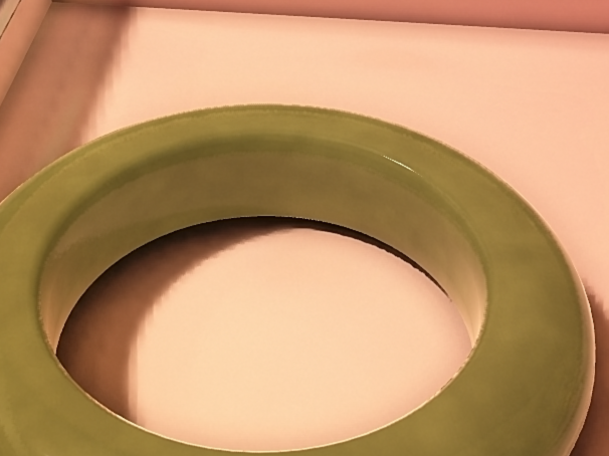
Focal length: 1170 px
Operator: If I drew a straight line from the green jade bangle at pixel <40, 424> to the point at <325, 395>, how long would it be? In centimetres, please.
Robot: approx. 4.1 centimetres
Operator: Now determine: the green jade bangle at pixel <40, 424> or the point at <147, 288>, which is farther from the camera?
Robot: the point at <147, 288>
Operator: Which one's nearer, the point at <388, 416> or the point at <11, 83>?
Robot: the point at <388, 416>
